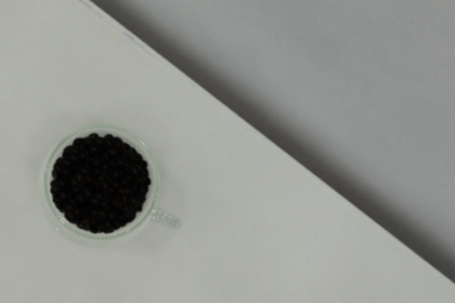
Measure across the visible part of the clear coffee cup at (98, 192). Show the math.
Actual span ~ 10.0 cm
Edges: (44, 216), (158, 166)
Span in pixels = sqrt((158 - 44)**2 + (216 - 166)**2) = 124 px
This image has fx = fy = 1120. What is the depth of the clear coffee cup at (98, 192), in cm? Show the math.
Depth = focal length * actual span / span in pixels = 1120 * 10.0 / 124 = 90.3 cm
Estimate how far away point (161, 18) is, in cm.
94.9
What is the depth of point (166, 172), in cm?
93.5
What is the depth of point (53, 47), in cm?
94.3
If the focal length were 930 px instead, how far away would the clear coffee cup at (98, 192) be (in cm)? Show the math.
Depth = focal length * actual span / span in pixels = 930 * 10.0 / 124 = 75.0 cm
